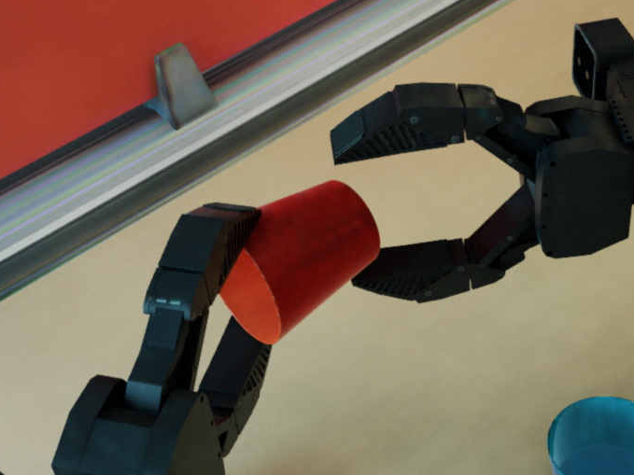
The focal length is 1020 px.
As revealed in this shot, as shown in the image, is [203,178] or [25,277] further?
[203,178]

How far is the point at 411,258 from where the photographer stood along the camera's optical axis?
64.0 centimetres

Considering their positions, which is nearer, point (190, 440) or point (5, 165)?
point (190, 440)

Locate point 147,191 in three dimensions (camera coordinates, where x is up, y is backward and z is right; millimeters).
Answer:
(45, -999, -166)

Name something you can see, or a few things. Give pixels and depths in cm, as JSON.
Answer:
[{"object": "blue plastic cup", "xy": [629, 454], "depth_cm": 66.9}, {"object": "red plastic cup", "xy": [277, 293], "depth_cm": 54.3}]

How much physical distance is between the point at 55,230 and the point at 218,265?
48.2 cm

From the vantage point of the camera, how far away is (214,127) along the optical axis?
100.6cm

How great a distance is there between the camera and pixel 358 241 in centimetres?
57.8

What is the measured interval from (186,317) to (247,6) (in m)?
0.599

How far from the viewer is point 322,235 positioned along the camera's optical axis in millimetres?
564

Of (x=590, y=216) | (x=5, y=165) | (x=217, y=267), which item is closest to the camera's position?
(x=217, y=267)

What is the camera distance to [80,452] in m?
0.452

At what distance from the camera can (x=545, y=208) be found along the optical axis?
0.586 m

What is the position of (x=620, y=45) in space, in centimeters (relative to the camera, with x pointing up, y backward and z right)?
(12.3, -64.4, 19.3)

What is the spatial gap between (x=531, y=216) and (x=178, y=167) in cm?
48.6

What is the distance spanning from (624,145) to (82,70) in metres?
0.536

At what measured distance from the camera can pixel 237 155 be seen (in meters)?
1.053

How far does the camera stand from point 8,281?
0.940 metres
